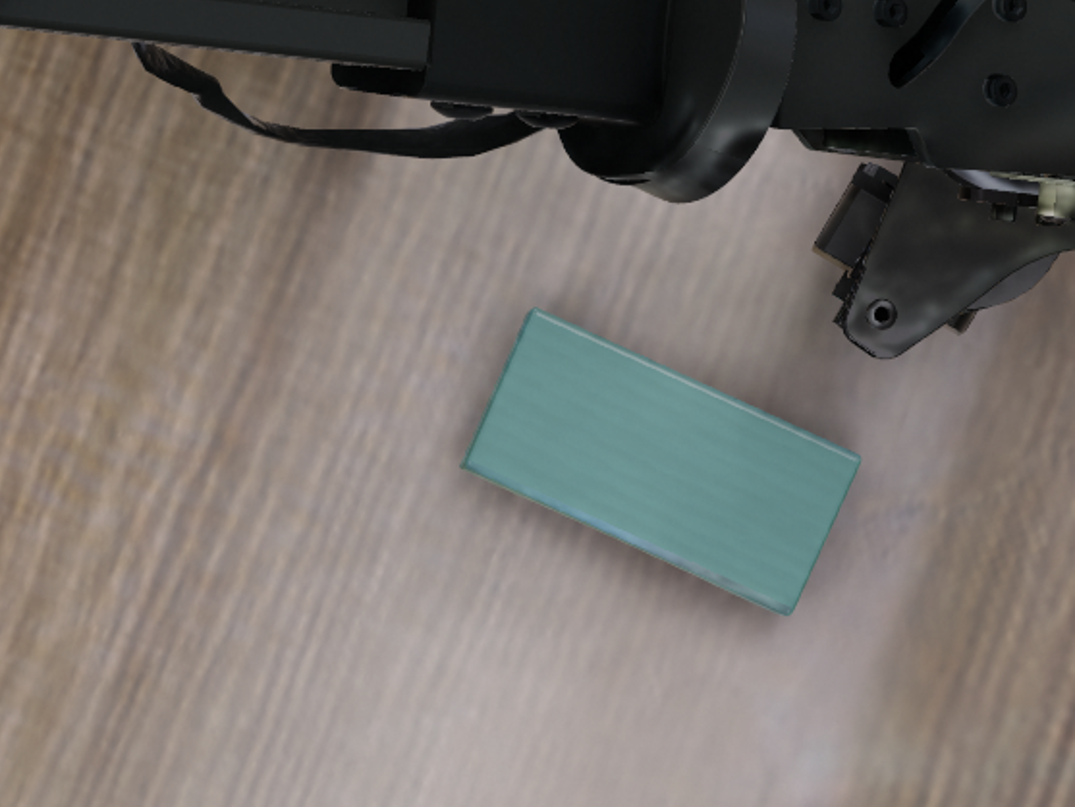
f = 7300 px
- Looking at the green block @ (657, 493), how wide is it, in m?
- approximately 0.03 m
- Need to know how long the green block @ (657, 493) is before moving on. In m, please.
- approximately 0.06 m
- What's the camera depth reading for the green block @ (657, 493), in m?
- approximately 1.24 m
